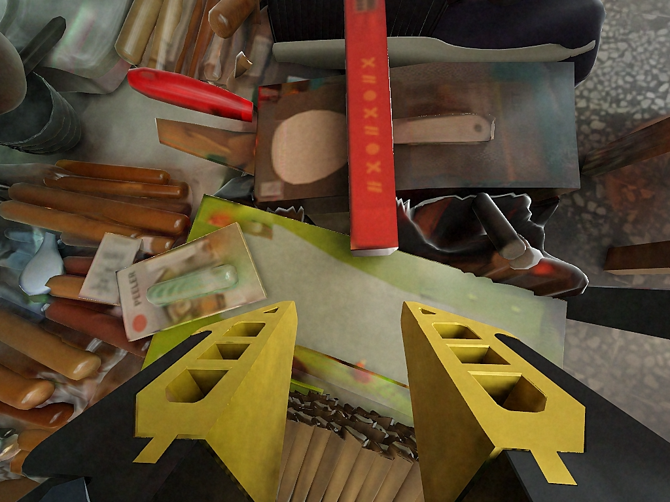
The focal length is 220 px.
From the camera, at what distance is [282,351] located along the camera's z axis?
7.7cm

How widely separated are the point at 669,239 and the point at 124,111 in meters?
0.858

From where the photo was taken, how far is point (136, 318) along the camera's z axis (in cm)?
19.5

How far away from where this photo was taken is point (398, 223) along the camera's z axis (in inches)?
7.37

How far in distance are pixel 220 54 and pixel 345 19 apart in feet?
0.688

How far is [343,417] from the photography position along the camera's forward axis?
0.150 meters

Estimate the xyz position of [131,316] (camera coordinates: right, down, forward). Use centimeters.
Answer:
(-18.6, 6.0, 19.6)

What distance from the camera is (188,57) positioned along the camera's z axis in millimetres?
281

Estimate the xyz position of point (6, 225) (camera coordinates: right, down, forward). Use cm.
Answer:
(-39.6, -3.1, 25.9)

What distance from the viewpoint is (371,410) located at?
0.168m

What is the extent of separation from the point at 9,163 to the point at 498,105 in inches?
25.00

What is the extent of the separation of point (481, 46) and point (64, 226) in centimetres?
49.4

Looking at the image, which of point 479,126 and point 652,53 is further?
point 652,53

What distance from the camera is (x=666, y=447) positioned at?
0.104ft

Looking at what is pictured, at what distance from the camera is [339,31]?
9.24 inches

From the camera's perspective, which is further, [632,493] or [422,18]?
[422,18]

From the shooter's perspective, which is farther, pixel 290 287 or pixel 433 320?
pixel 290 287
